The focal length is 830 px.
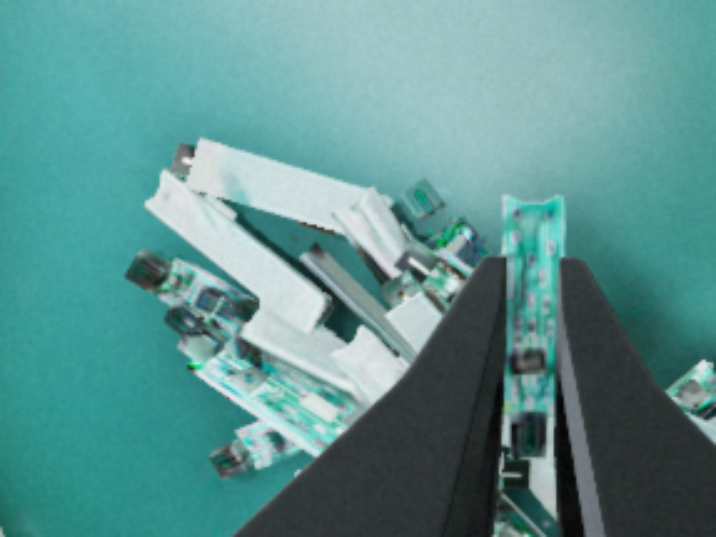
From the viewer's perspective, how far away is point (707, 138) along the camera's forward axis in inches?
5.20

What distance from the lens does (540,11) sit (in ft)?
0.43

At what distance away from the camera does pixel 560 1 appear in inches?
5.18

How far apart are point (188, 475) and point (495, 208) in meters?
0.08

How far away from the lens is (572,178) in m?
0.14

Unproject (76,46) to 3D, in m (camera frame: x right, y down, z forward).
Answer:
(-0.045, -0.037, 0.149)

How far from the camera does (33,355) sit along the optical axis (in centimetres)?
16.5

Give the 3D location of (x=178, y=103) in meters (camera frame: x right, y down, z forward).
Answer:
(-0.029, -0.028, 0.148)

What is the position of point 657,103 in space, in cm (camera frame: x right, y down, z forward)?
(5.0, -2.8, 13.2)

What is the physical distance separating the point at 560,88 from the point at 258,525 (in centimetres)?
9.7

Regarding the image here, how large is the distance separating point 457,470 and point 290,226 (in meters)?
0.09

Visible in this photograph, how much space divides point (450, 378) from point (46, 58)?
10.5cm

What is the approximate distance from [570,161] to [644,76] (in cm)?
1.9

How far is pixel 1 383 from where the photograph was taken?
0.550ft

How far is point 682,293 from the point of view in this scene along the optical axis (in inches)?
5.49

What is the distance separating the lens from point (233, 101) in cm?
14.6

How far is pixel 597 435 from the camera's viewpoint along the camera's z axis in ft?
0.22
